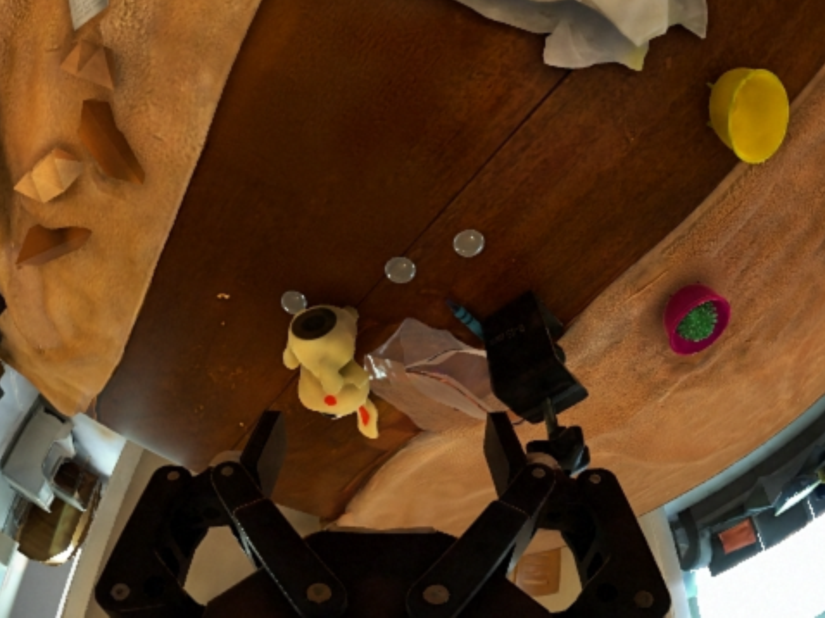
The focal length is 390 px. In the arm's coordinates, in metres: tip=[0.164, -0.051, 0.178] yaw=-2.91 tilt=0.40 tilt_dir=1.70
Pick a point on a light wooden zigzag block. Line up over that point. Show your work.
Light wooden zigzag block: at (49, 168)
Spot straight below the gripper: (394, 269)
Gap right in the picture ≈ -0.243 m
Gap up in the picture ≈ 0.096 m
Picture right, in the arm's axes = (cos(yaw), sin(yaw)) = (cos(-2.91), sin(-2.91)) = (-0.973, -0.230)
Picture up, in the arm's axes = (-sin(yaw), cos(yaw)) = (0.230, -0.973)
Move = gap right × picture right + gap up × picture up = -0.243 × (-0.973, -0.230) + 0.096 × (0.230, -0.973) = (0.259, -0.038) m
New position = tip + move = (0.164, -0.051) + (0.259, -0.038) = (0.423, -0.089) m
Length of the move = √(0.259² + (-0.038)²) = 0.262 m
Lined up before the move (within 0.02 m)? 0.262 ≥ 0.02, so no
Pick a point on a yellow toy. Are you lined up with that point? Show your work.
Yellow toy: at (332, 347)
Spot straight below the gripper: (394, 269)
Gap right in the picture ≈ -0.039 m
Gap up in the picture ≈ -0.033 m
Picture right, in the arm's axes = (cos(yaw), sin(yaw)) = (cos(-2.91), sin(-2.91)) = (-0.973, -0.230)
Picture up, in the arm's axes = (-sin(yaw), cos(yaw)) = (0.230, -0.973)
Move = gap right × picture right + gap up × picture up = -0.039 × (-0.973, -0.230) + (-0.033) × (0.230, -0.973) = (0.030, 0.041) m
New position = tip + move = (0.164, -0.051) + (0.030, 0.041) = (0.194, -0.010) m
Length of the move = √(0.030² + 0.041²) = 0.051 m
Lined up (within 0.02 m)? 0.051 ≥ 0.02, so no
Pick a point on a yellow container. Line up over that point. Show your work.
Yellow container: at (748, 125)
Spot straight below the gripper: (394, 269)
Gap right in the picture ≈ 0.236 m
Gap up in the picture ≈ 0.131 m
Picture right, in the arm's axes = (cos(yaw), sin(yaw)) = (cos(-2.91), sin(-2.91)) = (-0.973, -0.230)
Picture up, in the arm's axes = (-sin(yaw), cos(yaw)) = (0.230, -0.973)
Move = gap right × picture right + gap up × picture up = 0.236 × (-0.973, -0.230) + 0.131 × (0.230, -0.973) = (-0.199, -0.182) m
New position = tip + move = (0.164, -0.051) + (-0.199, -0.182) = (-0.035, -0.233) m
Length of the move = √((-0.199)² + (-0.182)²) = 0.270 m
Lined up before the move (within 0.02 m)? 0.270 ≥ 0.02, so no
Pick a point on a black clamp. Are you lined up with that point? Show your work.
Black clamp: at (542, 396)
Spot straight below the gripper: (394, 269)
Gap right in the picture ≈ 0.098 m
Gap up in the picture ≈ -0.049 m
Picture right, in the arm's axes = (cos(yaw), sin(yaw)) = (cos(-2.91), sin(-2.91)) = (-0.973, -0.230)
Picture up, in the arm's axes = (-sin(yaw), cos(yaw)) = (0.230, -0.973)
Move = gap right × picture right + gap up × picture up = 0.098 × (-0.973, -0.230) + (-0.049) × (0.230, -0.973) = (-0.107, 0.025) m
New position = tip + move = (0.164, -0.051) + (-0.107, 0.025) = (0.057, -0.026) m
Length of the move = √((-0.107)² + 0.025²) = 0.110 m
Lined up (within 0.02 m)? 0.110 ≥ 0.02, so no
